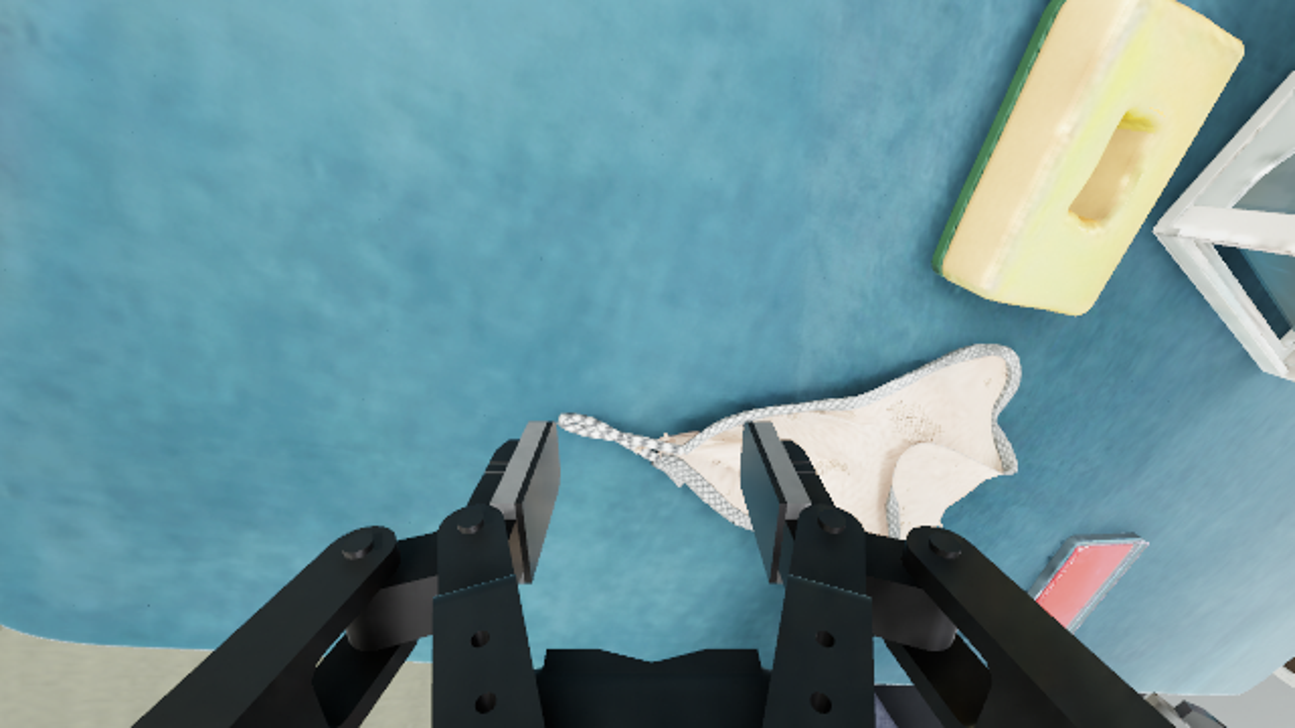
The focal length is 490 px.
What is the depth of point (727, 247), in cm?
19.8
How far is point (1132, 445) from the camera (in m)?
0.347
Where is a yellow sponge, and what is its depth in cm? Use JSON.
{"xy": [1034, 185], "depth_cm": 18.8}
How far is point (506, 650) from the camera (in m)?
0.065
